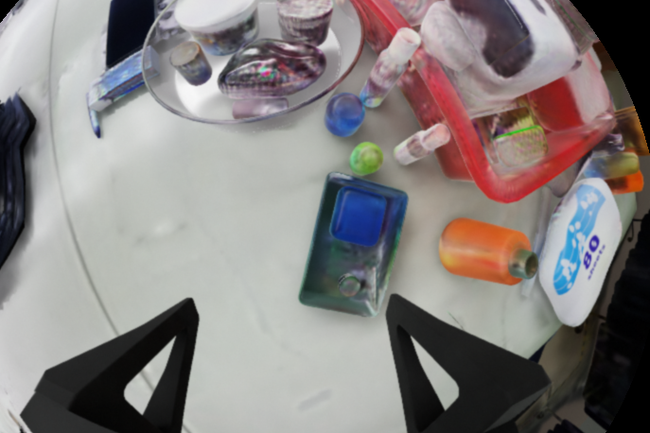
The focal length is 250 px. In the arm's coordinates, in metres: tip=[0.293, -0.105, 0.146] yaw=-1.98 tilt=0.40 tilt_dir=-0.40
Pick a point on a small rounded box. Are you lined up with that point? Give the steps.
Small rounded box: pixel (534, 147)
Where the gripper would land: (294, 261)
Error right in the image: about 0.199 m
Error up in the image: about 0.101 m
Image right, in the arm's axes = (cos(yaw), sin(yaw)) = (cos(-1.98), sin(-1.98)) = (-0.398, -0.917)
Image up, in the arm's axes = (-sin(yaw), cos(yaw)) = (0.917, -0.398)
Move = error right * image right + error up * image up = 0.199 * (-0.398, -0.917) + 0.101 * (0.917, -0.398) = (0.013, -0.223) m
Target = tip + move = (0.293, -0.105) + (0.013, -0.223) = (0.306, -0.328) m
Distance to move = sqrt(0.013^2 + (-0.223)^2) = 0.223 m
Lined up (within 0.02 m)? 0.223 >= 0.02, so no
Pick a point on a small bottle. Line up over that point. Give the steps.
Small bottle: pixel (413, 152)
Where the gripper would land: (294, 261)
Error right in the image: about 0.098 m
Error up in the image: about 0.093 m
Image right, in the arm's axes = (cos(yaw), sin(yaw)) = (cos(-1.98), sin(-1.98)) = (-0.398, -0.917)
Image up, in the arm's axes = (-sin(yaw), cos(yaw)) = (0.917, -0.398)
Move = error right * image right + error up * image up = 0.098 * (-0.398, -0.917) + 0.093 * (0.917, -0.398) = (0.046, -0.127) m
Target = tip + move = (0.293, -0.105) + (0.046, -0.127) = (0.339, -0.232) m
Distance to move = sqrt(0.046^2 + (-0.127)^2) = 0.135 m
Lined up before the move (within 0.02 m)? 0.135 >= 0.02, so no
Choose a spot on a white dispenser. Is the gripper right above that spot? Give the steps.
White dispenser: pixel (491, 38)
Where the gripper would land: (294, 261)
Error right in the image: about 0.120 m
Error up in the image: about 0.149 m
Image right, in the arm's axes = (cos(yaw), sin(yaw)) = (cos(-1.98), sin(-1.98)) = (-0.398, -0.917)
Image up, in the arm's axes = (-sin(yaw), cos(yaw)) = (0.917, -0.398)
Move = error right * image right + error up * image up = 0.120 * (-0.398, -0.917) + 0.149 * (0.917, -0.398) = (0.089, -0.169) m
Target = tip + move = (0.293, -0.105) + (0.089, -0.169) = (0.382, -0.274) m
Distance to move = sqrt(0.089^2 + (-0.169)^2) = 0.191 m
Lined up (within 0.02 m)? 0.191 >= 0.02, so no
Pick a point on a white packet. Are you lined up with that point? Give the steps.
White packet: pixel (566, 273)
Where the gripper would land: (294, 261)
Error right in the image: about 0.334 m
Error up in the image: about -0.023 m
Image right, in the arm's axes = (cos(yaw), sin(yaw)) = (cos(-1.98), sin(-1.98)) = (-0.398, -0.917)
Image up, in the arm's axes = (-sin(yaw), cos(yaw)) = (0.917, -0.398)
Move = error right * image right + error up * image up = 0.334 * (-0.398, -0.917) + (-0.023) * (0.917, -0.398) = (-0.154, -0.297) m
Target = tip + move = (0.293, -0.105) + (-0.154, -0.297) = (0.139, -0.402) m
Distance to move = sqrt((-0.154)^2 + (-0.297)^2) = 0.335 m
Lined up (within 0.02 m)? 0.335 >= 0.02, so no
